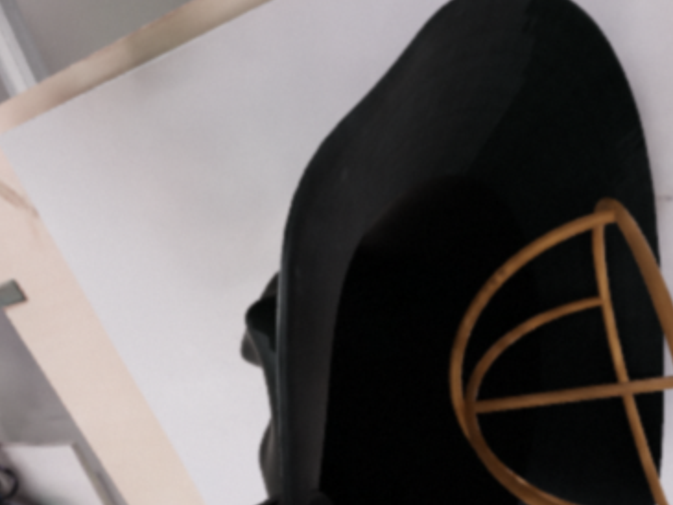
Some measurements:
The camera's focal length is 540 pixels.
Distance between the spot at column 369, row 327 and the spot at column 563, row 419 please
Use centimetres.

about 12.8 cm

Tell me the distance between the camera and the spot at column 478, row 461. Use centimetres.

about 30.7 cm

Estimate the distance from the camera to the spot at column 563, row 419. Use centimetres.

about 31.1 cm

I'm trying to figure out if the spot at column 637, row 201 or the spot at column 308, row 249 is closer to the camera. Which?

the spot at column 308, row 249

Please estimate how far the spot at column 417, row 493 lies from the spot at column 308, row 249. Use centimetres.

about 22.7 cm

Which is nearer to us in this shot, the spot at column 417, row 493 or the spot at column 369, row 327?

the spot at column 417, row 493

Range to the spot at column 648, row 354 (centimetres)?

about 30.3 cm

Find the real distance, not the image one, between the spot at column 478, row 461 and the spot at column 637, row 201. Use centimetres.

about 17.0 cm

